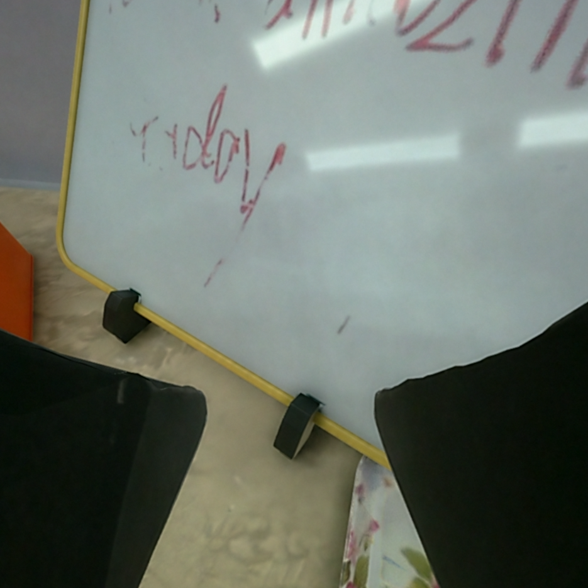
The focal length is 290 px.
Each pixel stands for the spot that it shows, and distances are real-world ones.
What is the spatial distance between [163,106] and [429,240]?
17.8cm

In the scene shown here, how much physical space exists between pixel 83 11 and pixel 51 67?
0.494 ft

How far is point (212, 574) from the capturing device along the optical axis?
0.14 metres

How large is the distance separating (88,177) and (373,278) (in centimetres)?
22.2

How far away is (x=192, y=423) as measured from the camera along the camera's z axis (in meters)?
0.09

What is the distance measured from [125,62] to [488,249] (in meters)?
0.24

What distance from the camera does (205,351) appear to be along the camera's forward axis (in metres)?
0.19

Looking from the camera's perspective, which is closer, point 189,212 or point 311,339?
point 311,339

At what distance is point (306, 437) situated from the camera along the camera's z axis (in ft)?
0.54

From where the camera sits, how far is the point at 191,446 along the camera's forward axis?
0.09 meters

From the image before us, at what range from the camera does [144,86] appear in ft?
0.62

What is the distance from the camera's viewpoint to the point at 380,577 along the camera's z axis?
133 millimetres

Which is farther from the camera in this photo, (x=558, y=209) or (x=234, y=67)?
(x=234, y=67)

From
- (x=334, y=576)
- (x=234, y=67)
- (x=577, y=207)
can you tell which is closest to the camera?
(x=577, y=207)

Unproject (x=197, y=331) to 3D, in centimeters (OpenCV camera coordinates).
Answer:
(-6.3, 2.5, 19.0)

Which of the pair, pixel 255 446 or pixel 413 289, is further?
pixel 255 446

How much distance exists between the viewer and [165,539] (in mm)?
145

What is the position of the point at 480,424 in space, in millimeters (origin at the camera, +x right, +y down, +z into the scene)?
(28, 20, 44)

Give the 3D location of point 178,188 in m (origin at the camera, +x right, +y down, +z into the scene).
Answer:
(-0.072, -0.066, 0.185)

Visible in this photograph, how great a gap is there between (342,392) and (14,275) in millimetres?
275

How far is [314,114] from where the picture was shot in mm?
145

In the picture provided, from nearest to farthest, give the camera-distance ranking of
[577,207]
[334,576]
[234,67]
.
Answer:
[577,207] → [334,576] → [234,67]

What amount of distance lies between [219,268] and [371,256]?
91 millimetres
